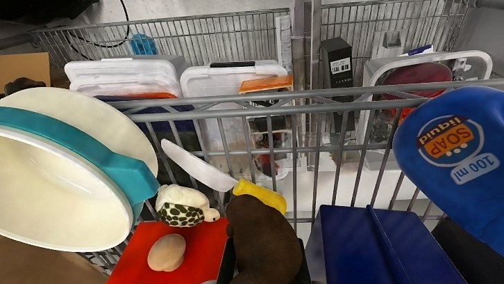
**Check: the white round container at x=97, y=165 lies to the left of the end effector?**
yes

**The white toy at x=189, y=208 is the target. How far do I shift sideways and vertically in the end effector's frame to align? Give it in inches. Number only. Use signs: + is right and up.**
[-2.7, -0.8]

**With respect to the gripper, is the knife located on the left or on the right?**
left

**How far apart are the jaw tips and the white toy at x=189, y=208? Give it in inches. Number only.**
3.9

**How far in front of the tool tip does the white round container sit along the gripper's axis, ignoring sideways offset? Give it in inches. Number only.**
0.7

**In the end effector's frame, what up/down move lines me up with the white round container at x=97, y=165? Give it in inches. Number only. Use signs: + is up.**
1.9

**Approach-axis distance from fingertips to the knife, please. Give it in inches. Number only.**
3.2

